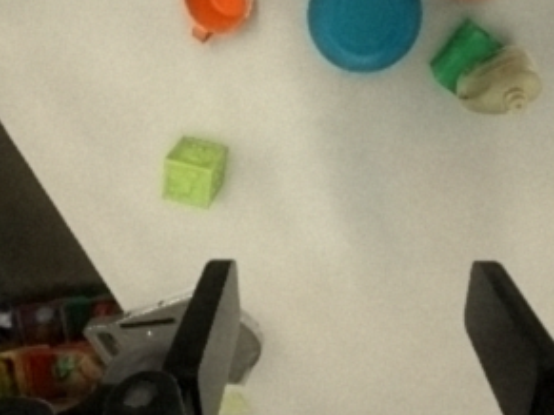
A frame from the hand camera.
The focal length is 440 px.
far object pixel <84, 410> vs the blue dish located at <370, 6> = the blue dish located at <370, 6>
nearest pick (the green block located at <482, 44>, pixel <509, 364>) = pixel <509, 364>
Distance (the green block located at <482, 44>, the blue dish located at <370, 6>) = 101 millimetres
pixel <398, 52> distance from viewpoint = 373 millimetres
